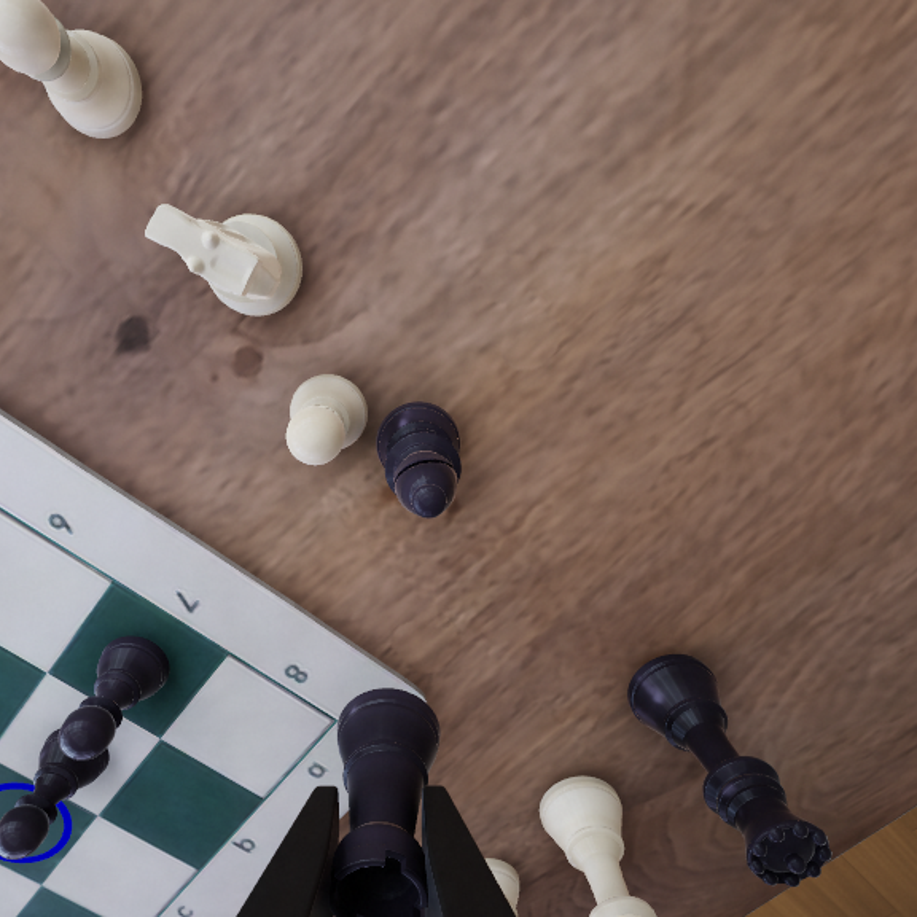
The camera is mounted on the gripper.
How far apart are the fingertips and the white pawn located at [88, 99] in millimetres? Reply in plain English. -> Distance from the fingertips to the white pawn located at [88, 99]: 151 millimetres.
